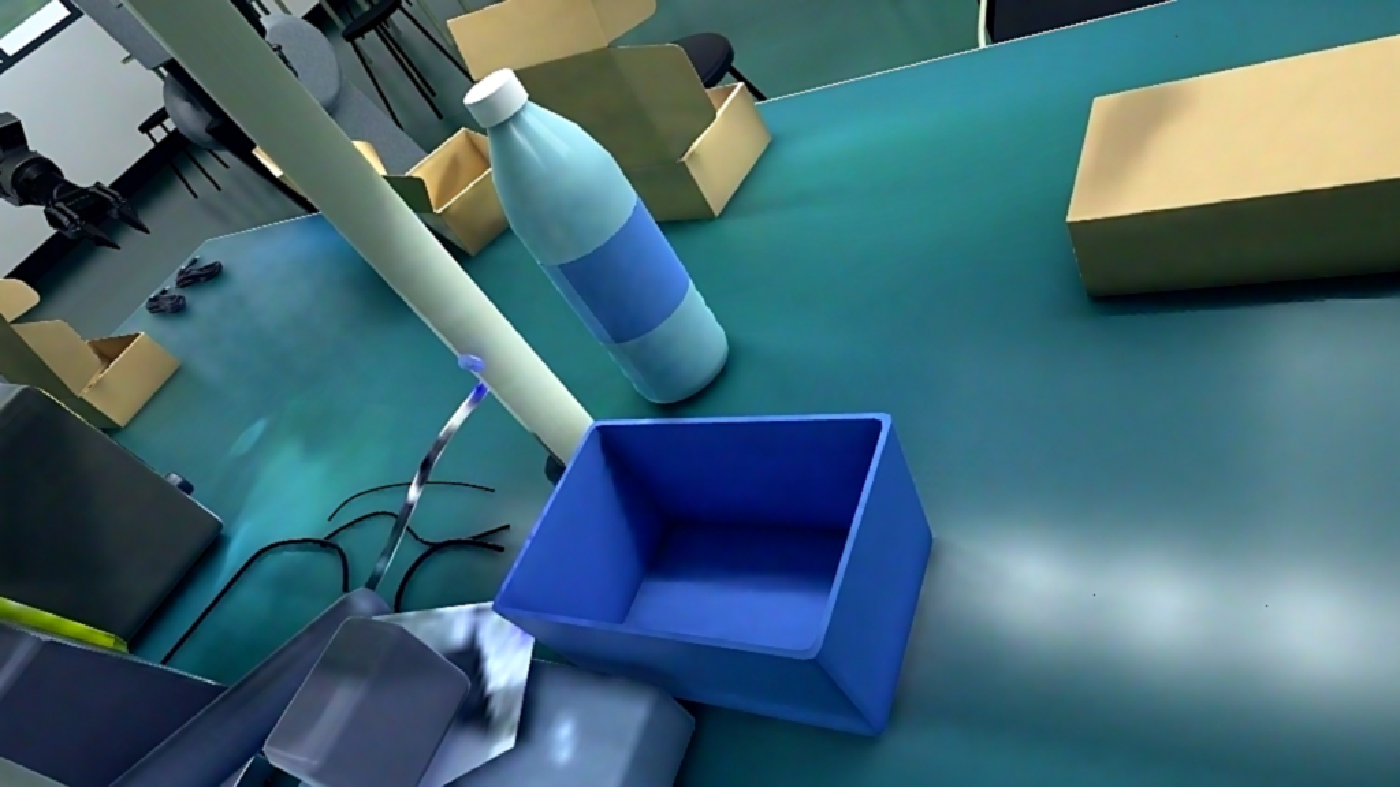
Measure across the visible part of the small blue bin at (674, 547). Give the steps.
Real size ≈ 18.0 cm
Edge pixels: (544, 508), (922, 583)
Apparent size = √((922 - 544)² + (583 - 508)²) = 385 px
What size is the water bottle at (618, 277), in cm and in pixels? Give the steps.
Real size ≈ 21.7 cm
Edge pixels: (485, 77), (695, 393)
Apparent size = √((695 - 485)² + (393 - 77)²) = 379 px
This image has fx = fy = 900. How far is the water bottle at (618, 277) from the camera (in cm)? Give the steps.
Depth = focal length · real size / apparent size = 900 · 21.7 / 379 = 51.5 cm
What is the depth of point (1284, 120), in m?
0.412
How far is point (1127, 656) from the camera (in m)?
0.338
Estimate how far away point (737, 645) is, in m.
0.326
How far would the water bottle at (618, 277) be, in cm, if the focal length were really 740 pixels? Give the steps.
Depth = focal length · real size / apparent size = 740 · 21.7 / 379 = 42.4 cm
